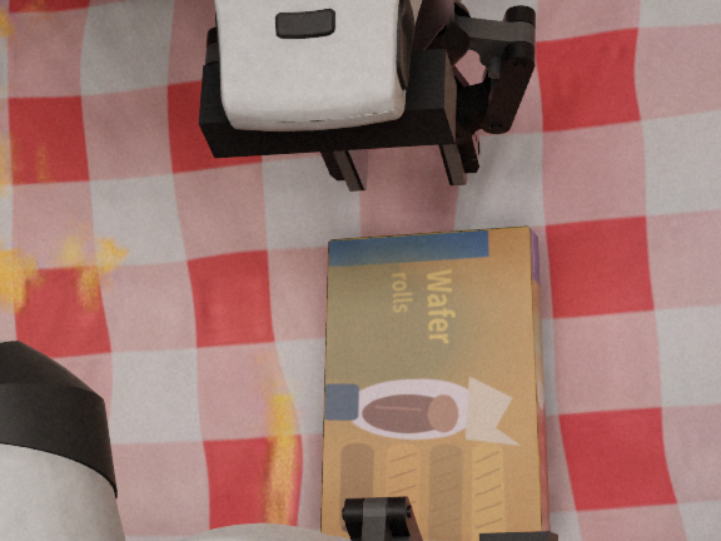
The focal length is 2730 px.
What's the range from the camera to the point at (249, 246)?
Answer: Around 1.23 meters.
What's the z-distance of the point at (200, 387) from the camera?
Answer: 1.23 meters from the camera.
How much distance separates the camera from the point at (104, 361)?
Answer: About 1.24 meters from the camera.
For this image, determine the depth of the point at (258, 137).
Answer: About 1.00 meters.
Find the depth of the point at (158, 360).
Answer: Approximately 1.23 meters.
